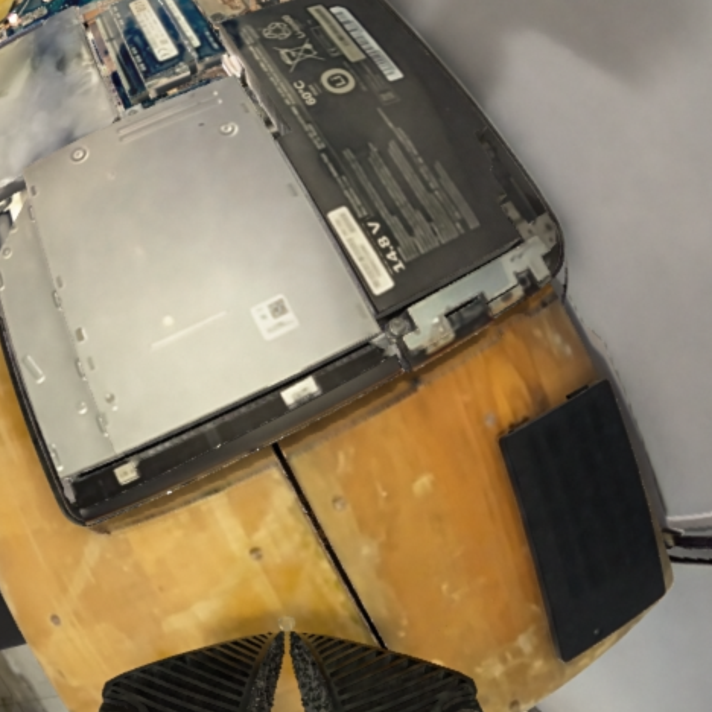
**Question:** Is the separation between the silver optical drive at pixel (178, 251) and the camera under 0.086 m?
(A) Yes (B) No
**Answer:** B

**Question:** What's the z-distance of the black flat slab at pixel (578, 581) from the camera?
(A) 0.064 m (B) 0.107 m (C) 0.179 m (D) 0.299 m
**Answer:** C

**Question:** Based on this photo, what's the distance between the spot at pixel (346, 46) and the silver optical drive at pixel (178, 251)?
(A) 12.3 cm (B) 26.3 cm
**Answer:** A

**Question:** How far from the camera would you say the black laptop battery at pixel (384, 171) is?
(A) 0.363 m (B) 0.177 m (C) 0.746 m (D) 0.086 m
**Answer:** B

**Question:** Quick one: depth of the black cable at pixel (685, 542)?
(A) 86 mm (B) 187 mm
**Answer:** B

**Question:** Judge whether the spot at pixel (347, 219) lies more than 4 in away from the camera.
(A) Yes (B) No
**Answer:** A

